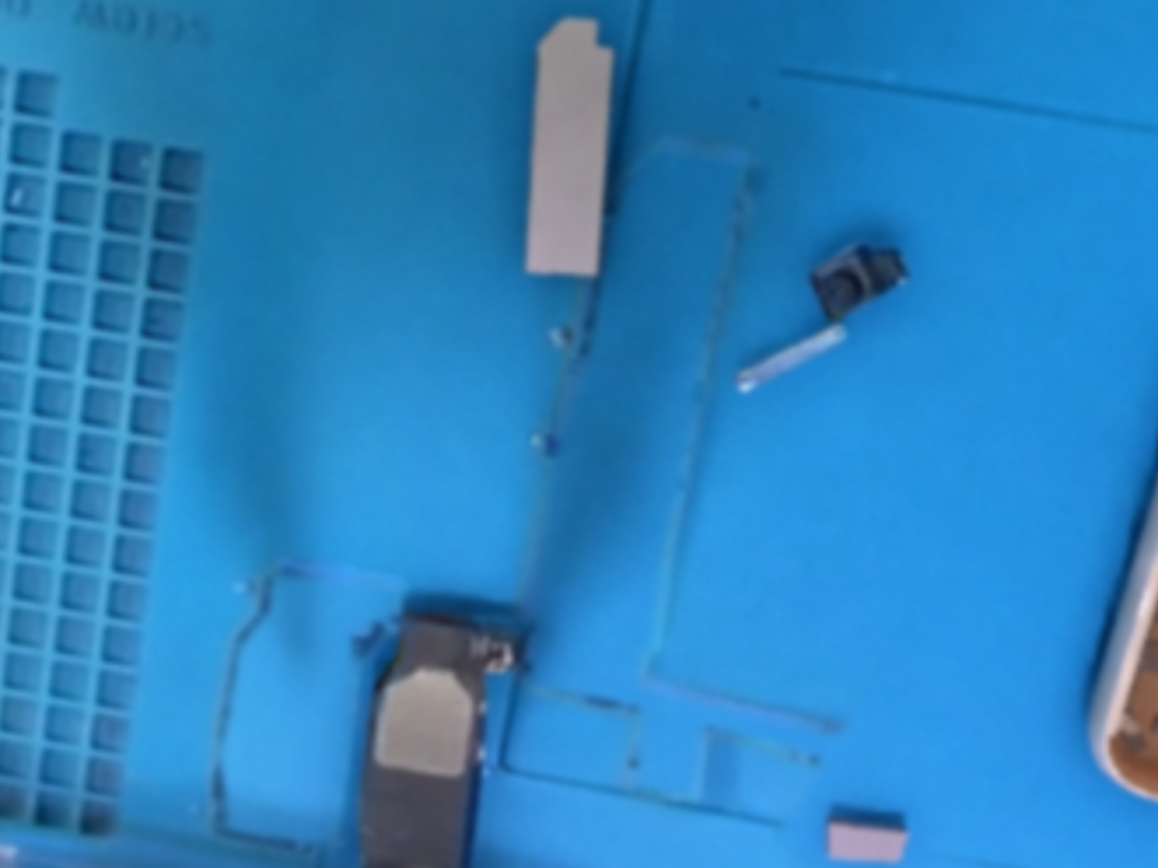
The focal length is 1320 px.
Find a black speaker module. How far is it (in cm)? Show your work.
Location: (425, 740)
Endpoints: (368, 737), (482, 763)
Apparent size = sqrt((482 - 368)**2 + (763 - 737)**2) = 117 px
Real size ~ 1.9 cm
Depth = focal length * real size / apparent size = 1320 * 1.9 / 117 = 21.4 cm
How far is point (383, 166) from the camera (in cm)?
20.3
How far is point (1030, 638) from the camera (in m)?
0.21
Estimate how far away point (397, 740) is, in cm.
21.2
